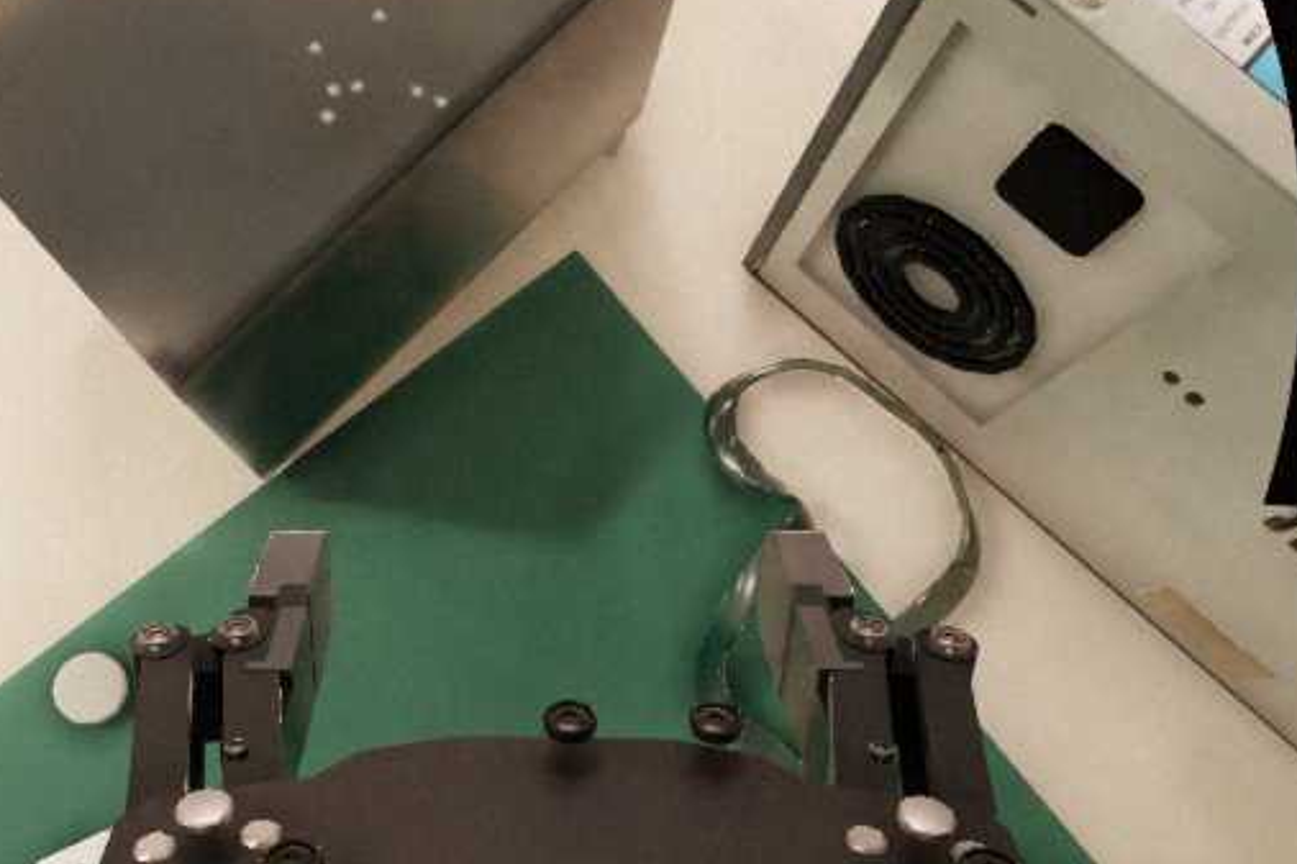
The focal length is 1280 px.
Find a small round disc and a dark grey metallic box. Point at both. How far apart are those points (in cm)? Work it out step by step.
Small round disc: at (85, 685), depth: about 35.9 cm
Dark grey metallic box: at (408, 101), depth: about 28.5 cm
Difference in the image plane: about 17.3 cm
Depth difference = 35.9 - 28.5 = 7.4 cm
Total distance = sqrt(difference in the image plane^2 + depth difference^2) = sqrt(17.3^2 + 7.4^2) = 18.8 cm
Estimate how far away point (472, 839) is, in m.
0.13
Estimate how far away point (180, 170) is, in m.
0.28
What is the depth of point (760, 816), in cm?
13.0
